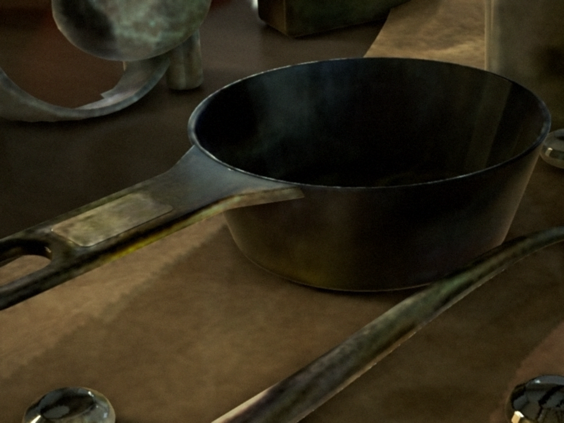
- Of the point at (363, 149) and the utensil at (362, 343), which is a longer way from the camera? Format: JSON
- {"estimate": "point at (363, 149)"}
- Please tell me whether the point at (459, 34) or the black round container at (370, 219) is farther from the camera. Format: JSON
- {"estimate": "point at (459, 34)"}
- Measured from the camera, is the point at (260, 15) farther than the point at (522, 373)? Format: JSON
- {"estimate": true}
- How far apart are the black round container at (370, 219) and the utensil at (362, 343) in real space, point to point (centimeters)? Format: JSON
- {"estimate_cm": 3.1}
